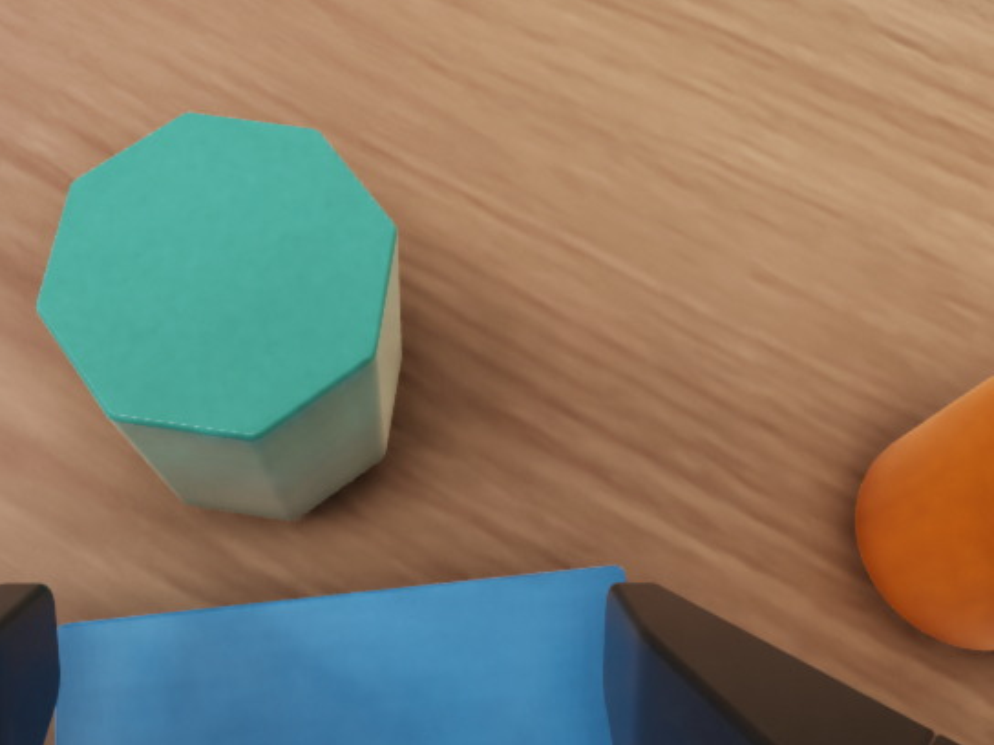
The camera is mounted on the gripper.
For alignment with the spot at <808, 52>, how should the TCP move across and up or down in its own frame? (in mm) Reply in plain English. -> The alignment correction needed for the spot at <808, 52> in the end effector's frame is 67 mm right and 50 mm up.
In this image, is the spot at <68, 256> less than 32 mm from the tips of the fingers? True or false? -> false
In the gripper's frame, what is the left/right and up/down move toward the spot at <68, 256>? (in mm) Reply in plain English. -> Aligning the claw with the spot at <68, 256> in the tool frame takes 28 mm left and 29 mm up.
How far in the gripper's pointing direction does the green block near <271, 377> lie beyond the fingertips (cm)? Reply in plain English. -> The fingertips would draw even with the green block near <271, 377> after a forward move of 1.9 cm.
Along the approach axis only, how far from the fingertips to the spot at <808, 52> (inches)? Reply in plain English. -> Ignoring sideways offset, the spot at <808, 52> is ahead of the fingertips along the approach axis by 3.5 in.
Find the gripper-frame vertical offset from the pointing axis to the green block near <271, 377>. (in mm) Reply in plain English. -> The gripper's vertical error to the green block near <271, 377>, expressed in its own frame, is 19 mm up.
